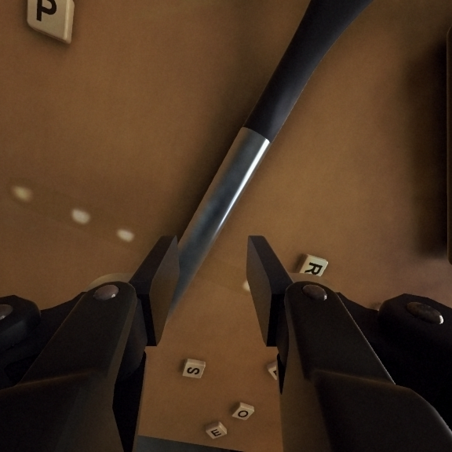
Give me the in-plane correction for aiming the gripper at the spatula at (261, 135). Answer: 0.025 m right and 0.055 m up
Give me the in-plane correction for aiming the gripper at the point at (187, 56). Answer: 0.015 m left and 0.097 m up
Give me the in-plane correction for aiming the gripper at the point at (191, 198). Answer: 0.016 m left and 0.017 m up
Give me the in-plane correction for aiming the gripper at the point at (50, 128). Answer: 0.098 m left and 0.061 m up
